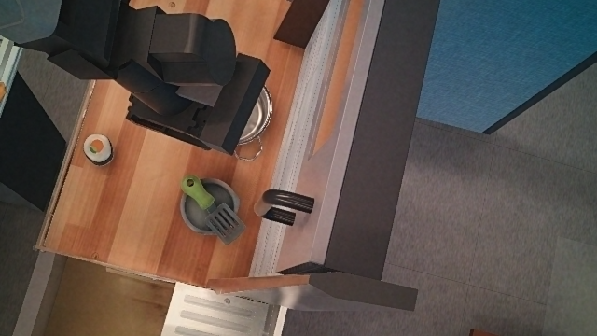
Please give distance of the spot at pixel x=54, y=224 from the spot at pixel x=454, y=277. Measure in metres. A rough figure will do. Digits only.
0.9

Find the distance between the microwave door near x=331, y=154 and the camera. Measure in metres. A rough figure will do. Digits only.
0.4

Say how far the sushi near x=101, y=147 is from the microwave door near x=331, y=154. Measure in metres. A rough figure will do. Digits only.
0.5

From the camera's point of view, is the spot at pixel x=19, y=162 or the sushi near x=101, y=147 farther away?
spot at pixel x=19, y=162

